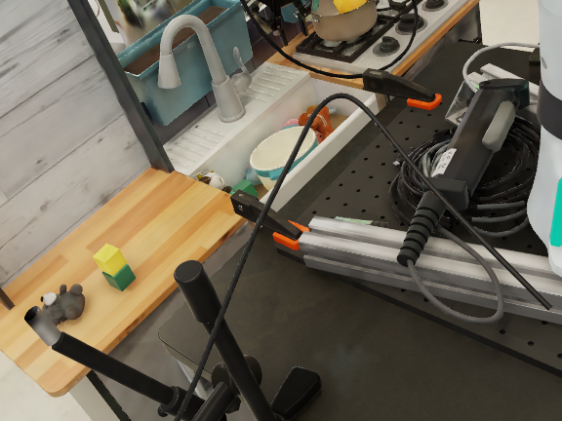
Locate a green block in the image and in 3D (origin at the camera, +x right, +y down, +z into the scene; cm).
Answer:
(119, 284), at (-22.9, 10.5, 98.3)

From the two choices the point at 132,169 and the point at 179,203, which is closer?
the point at 179,203

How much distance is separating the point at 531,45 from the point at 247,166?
1.814 feet

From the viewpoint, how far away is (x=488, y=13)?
240.0 centimetres

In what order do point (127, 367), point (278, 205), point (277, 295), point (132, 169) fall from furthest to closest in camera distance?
1. point (132, 169)
2. point (278, 205)
3. point (277, 295)
4. point (127, 367)

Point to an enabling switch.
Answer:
(479,117)

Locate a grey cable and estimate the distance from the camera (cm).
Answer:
(412,268), 60.6 cm

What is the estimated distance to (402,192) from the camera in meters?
0.755

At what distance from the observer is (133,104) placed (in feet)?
3.589

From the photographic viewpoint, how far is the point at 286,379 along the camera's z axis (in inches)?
24.53

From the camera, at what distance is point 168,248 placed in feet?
3.405

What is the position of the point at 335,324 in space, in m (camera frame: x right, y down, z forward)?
(0.052, 0.110, 0.677)

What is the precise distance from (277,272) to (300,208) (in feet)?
0.331

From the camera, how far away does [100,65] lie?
1081 mm

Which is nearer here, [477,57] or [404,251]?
[404,251]

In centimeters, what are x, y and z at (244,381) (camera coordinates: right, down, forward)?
(-2.9, 13.4, 54.4)

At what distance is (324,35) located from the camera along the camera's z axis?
1279 millimetres

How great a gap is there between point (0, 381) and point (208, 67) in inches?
40.73

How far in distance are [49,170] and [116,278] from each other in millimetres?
223

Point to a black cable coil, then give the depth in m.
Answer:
(512,174), 0.694 m

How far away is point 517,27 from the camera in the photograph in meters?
2.284

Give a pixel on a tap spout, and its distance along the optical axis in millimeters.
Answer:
(170, 67), 1116 millimeters

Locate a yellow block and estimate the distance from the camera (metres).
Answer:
(115,260), 0.972 metres
